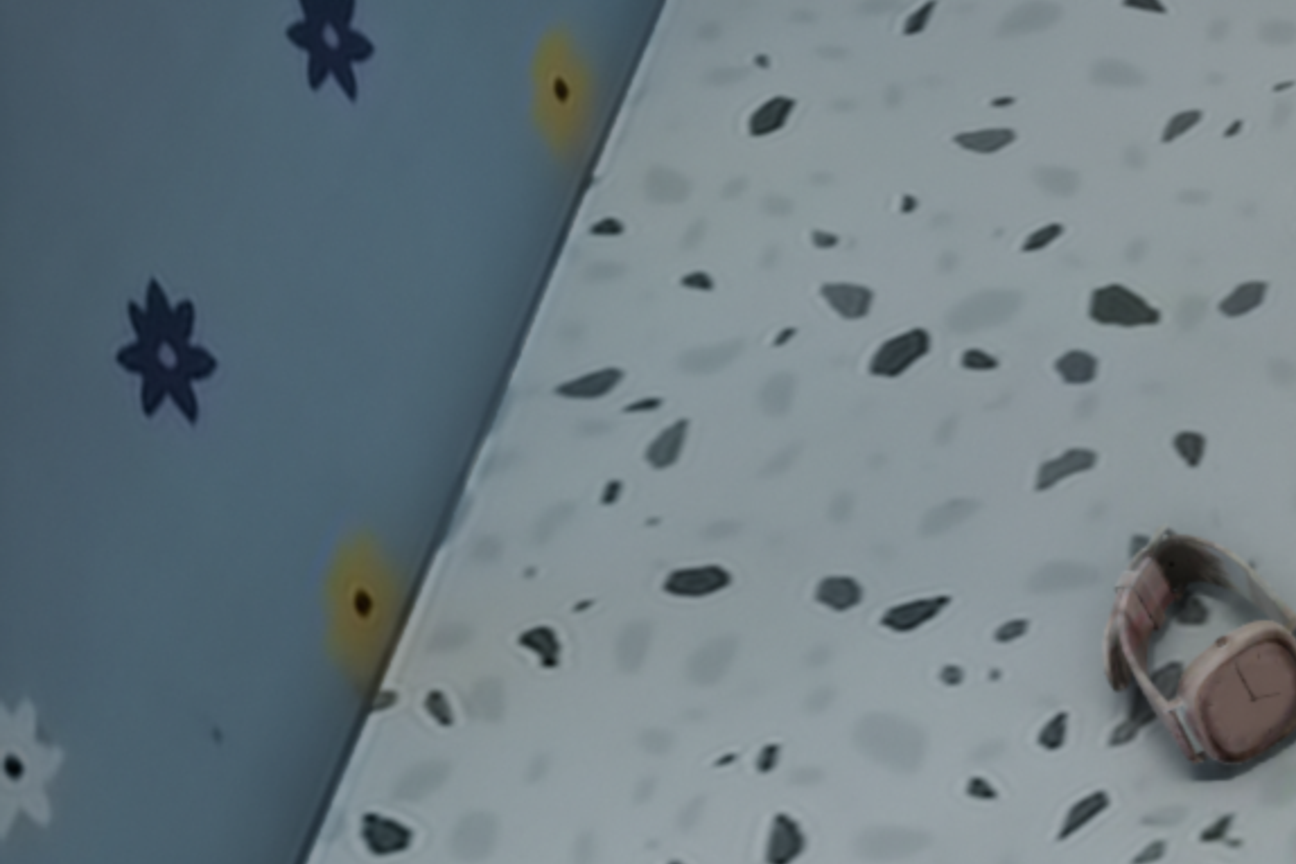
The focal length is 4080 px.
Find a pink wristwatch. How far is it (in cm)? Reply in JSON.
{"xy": [1231, 691], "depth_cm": 100.9}
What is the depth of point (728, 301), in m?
1.22
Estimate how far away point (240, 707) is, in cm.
107.9
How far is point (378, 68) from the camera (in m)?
1.17
